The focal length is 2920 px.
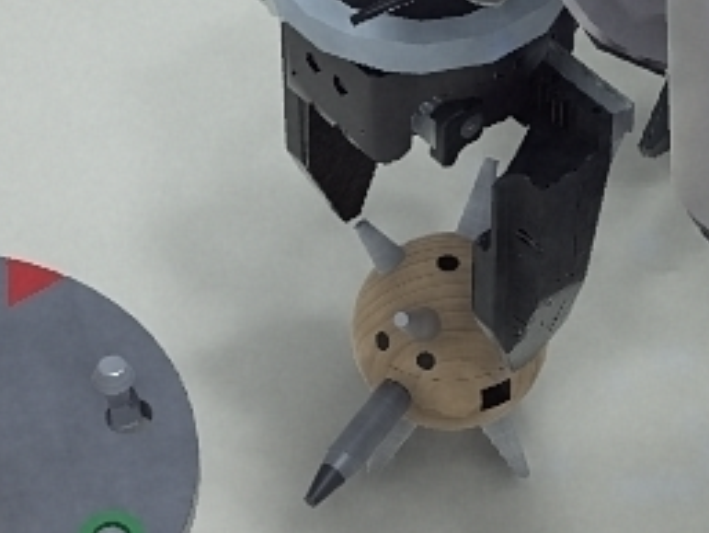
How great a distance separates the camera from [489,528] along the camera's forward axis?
77.1 centimetres

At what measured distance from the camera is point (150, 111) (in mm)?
886

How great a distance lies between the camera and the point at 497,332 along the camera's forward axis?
709 mm

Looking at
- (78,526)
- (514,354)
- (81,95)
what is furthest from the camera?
(81,95)

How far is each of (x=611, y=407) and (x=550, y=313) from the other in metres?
0.094

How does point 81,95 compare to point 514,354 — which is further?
point 81,95

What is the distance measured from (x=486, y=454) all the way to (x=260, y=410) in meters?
0.063

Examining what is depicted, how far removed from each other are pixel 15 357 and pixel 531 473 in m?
0.180

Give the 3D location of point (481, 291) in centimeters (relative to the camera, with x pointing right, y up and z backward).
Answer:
(3.0, -0.6, -70.2)

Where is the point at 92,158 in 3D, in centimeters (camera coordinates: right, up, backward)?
(-7.8, 3.2, -87.3)

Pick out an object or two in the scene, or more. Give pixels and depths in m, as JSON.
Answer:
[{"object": "dark grey peg", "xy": [395, 401], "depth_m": 0.751}, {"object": "wooden belly", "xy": [470, 396], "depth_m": 0.752}]

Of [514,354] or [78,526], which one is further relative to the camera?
[514,354]

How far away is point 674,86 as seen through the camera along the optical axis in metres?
0.477

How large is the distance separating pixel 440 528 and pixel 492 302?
3.70 inches

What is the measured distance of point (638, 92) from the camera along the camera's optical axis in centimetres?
88.4

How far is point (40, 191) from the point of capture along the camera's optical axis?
86.4cm

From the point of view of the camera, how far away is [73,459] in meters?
0.635

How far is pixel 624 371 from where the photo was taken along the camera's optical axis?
0.807 metres
